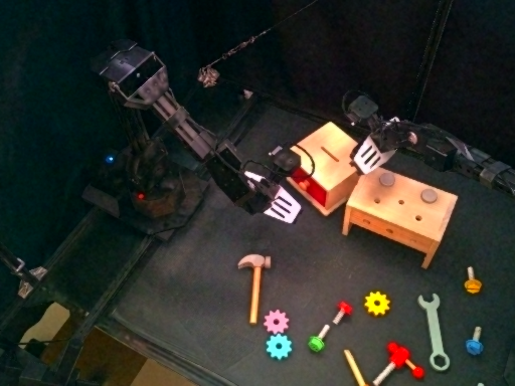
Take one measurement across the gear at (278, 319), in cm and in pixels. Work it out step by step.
Actual span ~ 5.4 cm
Opposite edges: (267, 331), (285, 313)
Span in the image = sqrt((285 - 267)**2 + (331 - 313)**2) = 25 px
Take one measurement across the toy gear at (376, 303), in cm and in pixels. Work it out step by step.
Actual span ~ 5.6 cm
Opposite edges: (375, 316), (378, 291)
Span in the image = sqrt((378 - 375)**2 + (316 - 291)**2) = 25 px
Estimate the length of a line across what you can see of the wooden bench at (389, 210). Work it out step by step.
Actual span ~ 20.6 cm
Opposite edges: (351, 194), (443, 233)
Span in the image = sqrt((443 - 351)**2 + (233 - 194)**2) = 100 px
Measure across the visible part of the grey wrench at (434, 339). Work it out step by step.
Actual span ~ 14.1 cm
Opposite edges: (428, 302), (440, 370)
Span in the image = sqrt((440 - 428)**2 + (370 - 302)**2) = 69 px
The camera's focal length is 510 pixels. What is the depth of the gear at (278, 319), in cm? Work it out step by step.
Distance from the camera = focal length * actual span / span in the image = 510 * 5.4 / 25 = 110.2 cm
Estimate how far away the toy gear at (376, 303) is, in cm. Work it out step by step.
Distance from the camera = focal length * actual span / span in the image = 510 * 5.6 / 25 = 114.2 cm
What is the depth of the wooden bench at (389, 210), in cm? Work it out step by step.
Distance from the camera = focal length * actual span / span in the image = 510 * 20.6 / 100 = 105.1 cm
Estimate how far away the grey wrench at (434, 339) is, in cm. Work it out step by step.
Distance from the camera = focal length * actual span / span in the image = 510 * 14.1 / 69 = 104.2 cm
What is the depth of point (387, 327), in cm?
108.7
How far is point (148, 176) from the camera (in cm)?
115.0
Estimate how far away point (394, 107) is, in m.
1.26
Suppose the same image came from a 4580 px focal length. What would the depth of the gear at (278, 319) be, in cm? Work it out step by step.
Distance from the camera = focal length * actual span / span in the image = 4580 * 5.4 / 25 = 989.3 cm
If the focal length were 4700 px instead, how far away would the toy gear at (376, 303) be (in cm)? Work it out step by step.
Distance from the camera = focal length * actual span / span in the image = 4700 * 5.6 / 25 = 1052.8 cm
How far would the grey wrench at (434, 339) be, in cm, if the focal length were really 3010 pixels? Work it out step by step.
Distance from the camera = focal length * actual span / span in the image = 3010 * 14.1 / 69 = 615.1 cm
